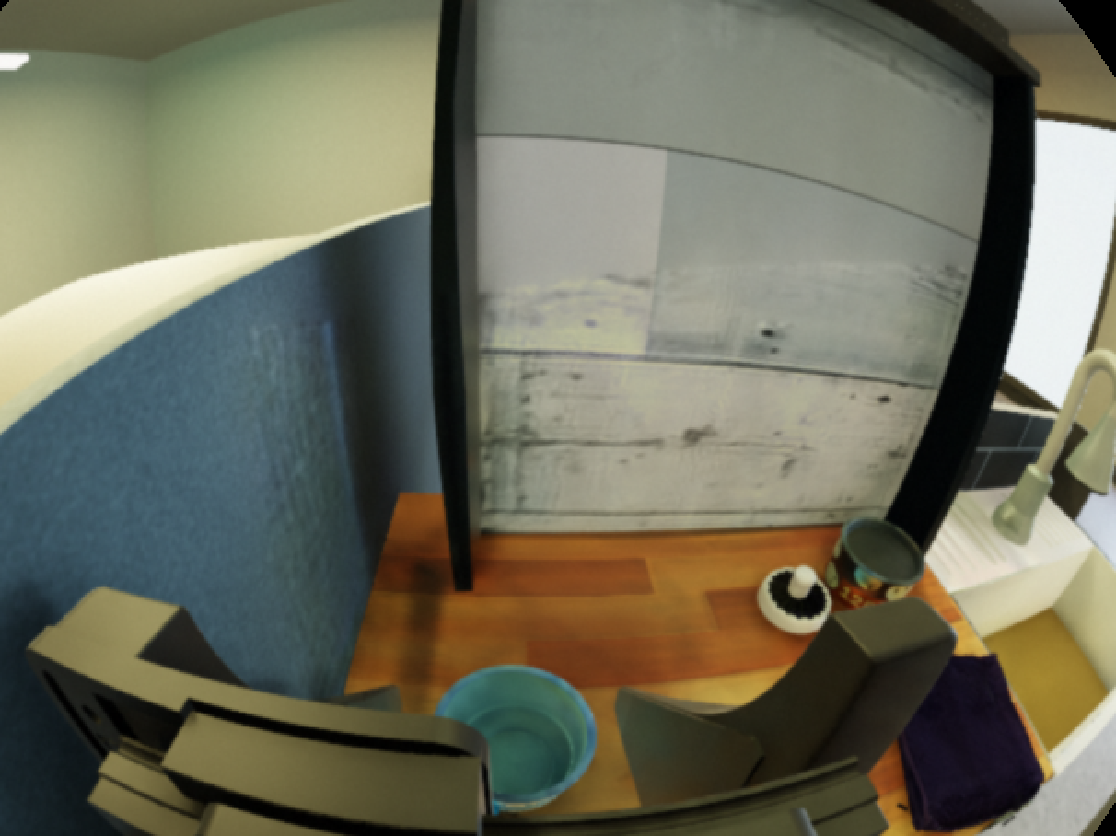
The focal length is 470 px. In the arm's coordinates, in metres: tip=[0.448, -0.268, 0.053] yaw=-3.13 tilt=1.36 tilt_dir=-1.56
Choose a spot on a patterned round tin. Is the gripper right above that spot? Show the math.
Patterned round tin: at (879, 557)
Spot straight below the gripper: (509, 753)
Gap right in the picture ≈ 0.230 m
Gap up in the picture ≈ 0.080 m
Picture right, in the arm's axes = (cos(yaw), sin(yaw)) = (cos(-3.13), sin(-3.13)) = (-1.000, -0.012)
Picture up, in the arm's axes = (-sin(yaw), cos(yaw)) = (0.012, -1.000)
Move = gap right * picture right + gap up * picture up = 0.230 * (-1.000, -0.012) + 0.080 * (0.012, -1.000) = (-0.229, -0.083) m
Goal = tip + move = (0.448, -0.268) + (-0.229, -0.083) = (0.219, -0.351) m
Distance to move = sqrt((-0.229)^2 + (-0.083)^2) = 0.244 m
Lined up (within 0.02 m)? 0.244 >= 0.02, so no
